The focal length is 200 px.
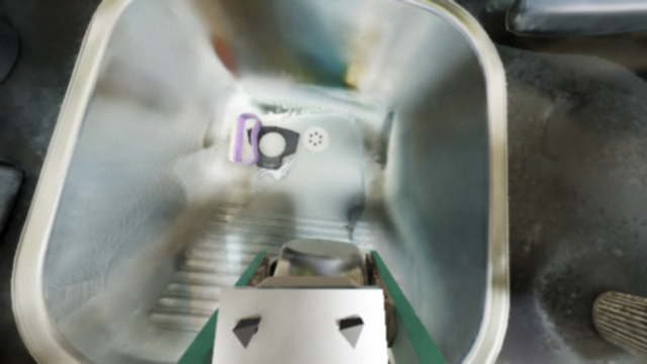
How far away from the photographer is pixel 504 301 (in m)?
0.183

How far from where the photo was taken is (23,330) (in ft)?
0.525

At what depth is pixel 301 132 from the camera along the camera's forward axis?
15.70 inches

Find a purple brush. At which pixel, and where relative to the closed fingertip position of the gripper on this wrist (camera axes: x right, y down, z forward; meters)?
(236, 140), offset (-0.160, -0.136, 0.237)

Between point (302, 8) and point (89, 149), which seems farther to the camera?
point (302, 8)

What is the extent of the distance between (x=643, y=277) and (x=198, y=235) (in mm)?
507

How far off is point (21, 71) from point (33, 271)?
191mm

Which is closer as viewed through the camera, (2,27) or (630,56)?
(2,27)

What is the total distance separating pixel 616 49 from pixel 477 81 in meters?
0.170

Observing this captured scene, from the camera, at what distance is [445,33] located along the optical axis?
0.235 metres

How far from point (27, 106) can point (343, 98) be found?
0.397 metres

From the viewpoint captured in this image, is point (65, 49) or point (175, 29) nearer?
point (65, 49)

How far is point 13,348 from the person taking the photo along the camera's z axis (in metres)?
0.160

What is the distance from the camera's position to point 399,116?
382mm

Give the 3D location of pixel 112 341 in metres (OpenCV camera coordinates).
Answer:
(-0.192, 0.145, 0.178)

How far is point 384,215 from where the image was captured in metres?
0.351

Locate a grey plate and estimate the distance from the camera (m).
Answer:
(277, 162), 0.379 m

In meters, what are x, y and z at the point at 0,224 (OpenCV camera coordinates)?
(-0.272, 0.036, 0.165)

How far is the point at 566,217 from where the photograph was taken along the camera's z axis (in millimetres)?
199
